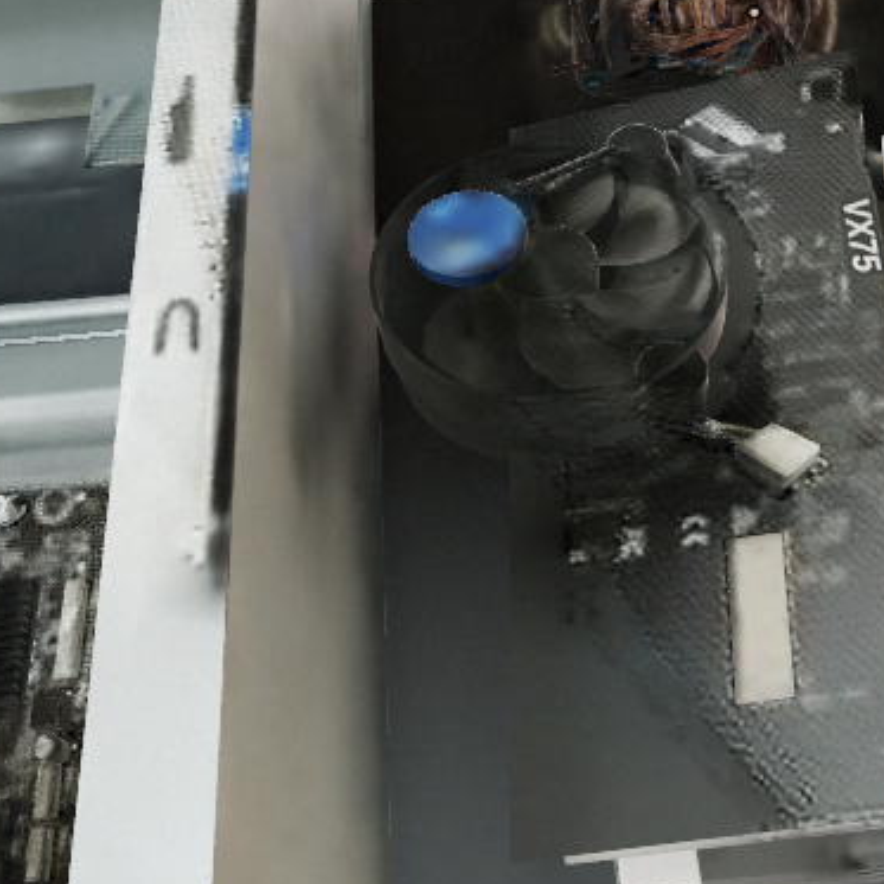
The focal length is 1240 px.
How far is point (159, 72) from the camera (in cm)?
21.6
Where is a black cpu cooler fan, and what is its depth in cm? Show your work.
Pixel: (610, 323)
Opposite edges: (398, 377), (727, 296)
Size in pixels = √((727 - 398)² + (377 - 296)²) = 339 px
True size ≈ 7.5 cm
Distance = focal length · true size / size in pixels = 1240 · 7.5 / 339 = 27.4 cm
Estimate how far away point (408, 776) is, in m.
0.287
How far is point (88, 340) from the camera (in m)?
0.408
